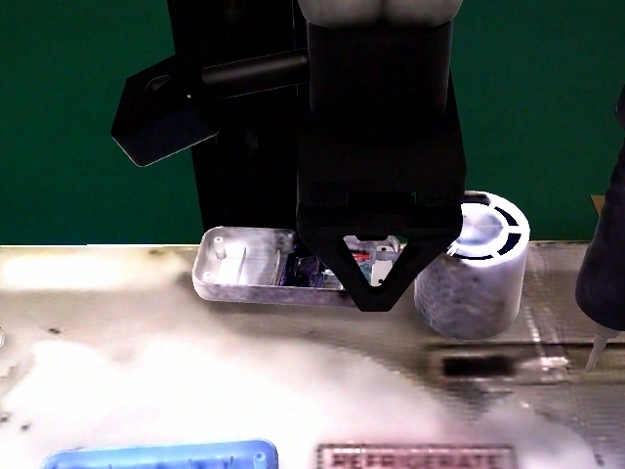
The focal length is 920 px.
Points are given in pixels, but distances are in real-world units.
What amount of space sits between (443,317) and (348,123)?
12.8cm

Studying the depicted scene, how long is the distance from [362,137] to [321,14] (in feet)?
0.171

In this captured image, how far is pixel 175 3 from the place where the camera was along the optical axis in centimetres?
65.0

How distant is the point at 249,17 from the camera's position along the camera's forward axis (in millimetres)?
673

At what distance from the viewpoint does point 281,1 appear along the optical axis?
25.46 inches

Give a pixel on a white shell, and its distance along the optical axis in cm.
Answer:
(250, 268), 47.9 cm

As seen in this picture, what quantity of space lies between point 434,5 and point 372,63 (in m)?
0.030

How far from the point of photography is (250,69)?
369 millimetres

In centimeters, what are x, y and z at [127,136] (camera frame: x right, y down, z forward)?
(-7.5, -4.0, 37.2)

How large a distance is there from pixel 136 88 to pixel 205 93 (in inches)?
1.40

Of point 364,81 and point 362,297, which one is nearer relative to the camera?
point 364,81

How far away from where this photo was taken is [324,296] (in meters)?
0.448

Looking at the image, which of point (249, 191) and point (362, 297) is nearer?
point (362, 297)

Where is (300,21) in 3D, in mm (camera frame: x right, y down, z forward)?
(-9, -156, 675)

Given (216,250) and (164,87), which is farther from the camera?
(216,250)

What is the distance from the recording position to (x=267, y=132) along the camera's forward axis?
74.5cm

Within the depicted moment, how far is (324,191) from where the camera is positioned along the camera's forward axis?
0.350m

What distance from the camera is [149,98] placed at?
37.3 centimetres
